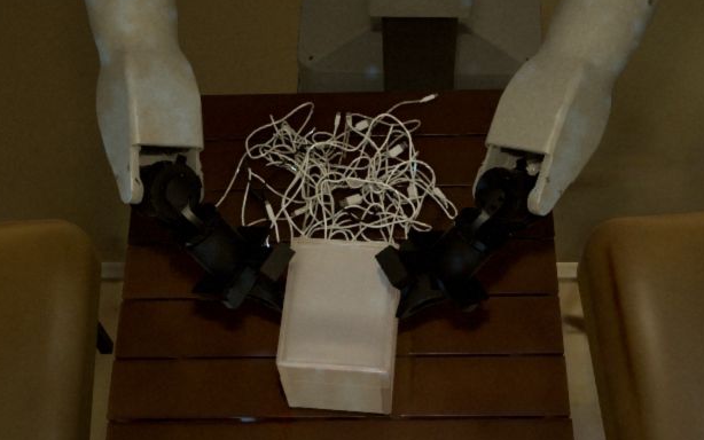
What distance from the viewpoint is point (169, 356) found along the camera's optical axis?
1.436 meters

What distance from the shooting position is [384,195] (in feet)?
5.036

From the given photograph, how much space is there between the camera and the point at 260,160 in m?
1.570

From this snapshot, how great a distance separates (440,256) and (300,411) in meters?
0.314

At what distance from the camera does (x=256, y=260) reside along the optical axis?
1.199m

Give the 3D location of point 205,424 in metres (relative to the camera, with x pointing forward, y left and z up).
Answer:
(1.391, 0.188, -0.263)

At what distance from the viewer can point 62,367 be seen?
176.2 cm

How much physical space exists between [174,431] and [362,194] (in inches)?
16.33

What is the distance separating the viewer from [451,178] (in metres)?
1.543

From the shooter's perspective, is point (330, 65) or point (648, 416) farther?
point (330, 65)

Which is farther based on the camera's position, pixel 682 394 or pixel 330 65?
pixel 330 65

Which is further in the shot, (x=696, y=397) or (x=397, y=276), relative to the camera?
(x=696, y=397)

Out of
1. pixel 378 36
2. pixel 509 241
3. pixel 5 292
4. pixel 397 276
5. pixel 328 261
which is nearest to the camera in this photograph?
pixel 397 276

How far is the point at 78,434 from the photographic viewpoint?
1737 millimetres

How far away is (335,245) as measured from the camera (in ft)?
4.303

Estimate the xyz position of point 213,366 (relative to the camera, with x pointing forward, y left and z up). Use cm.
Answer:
(142.7, 18.2, -19.3)

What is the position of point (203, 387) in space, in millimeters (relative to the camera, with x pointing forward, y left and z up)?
(1414, 194, -220)

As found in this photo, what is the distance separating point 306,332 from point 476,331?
0.279 m

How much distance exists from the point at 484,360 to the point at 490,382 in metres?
0.030

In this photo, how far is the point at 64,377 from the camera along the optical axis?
1.756 m

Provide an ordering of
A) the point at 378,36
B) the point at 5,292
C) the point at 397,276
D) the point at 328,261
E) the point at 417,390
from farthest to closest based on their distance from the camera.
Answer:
1. the point at 378,36
2. the point at 5,292
3. the point at 417,390
4. the point at 328,261
5. the point at 397,276

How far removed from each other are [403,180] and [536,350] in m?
0.307

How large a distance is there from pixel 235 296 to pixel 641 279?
2.786ft
